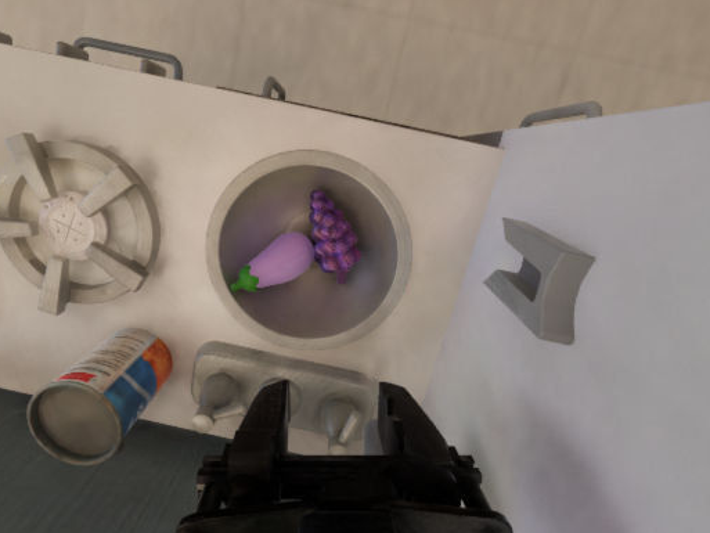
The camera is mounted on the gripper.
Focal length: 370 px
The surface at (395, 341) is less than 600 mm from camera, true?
yes
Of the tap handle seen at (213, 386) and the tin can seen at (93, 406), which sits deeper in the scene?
It would be the tap handle.
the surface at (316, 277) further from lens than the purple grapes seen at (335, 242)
yes
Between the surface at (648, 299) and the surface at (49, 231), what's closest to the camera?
The surface at (648, 299), it seems.
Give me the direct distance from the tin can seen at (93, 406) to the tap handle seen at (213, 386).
Roughly 81 mm.
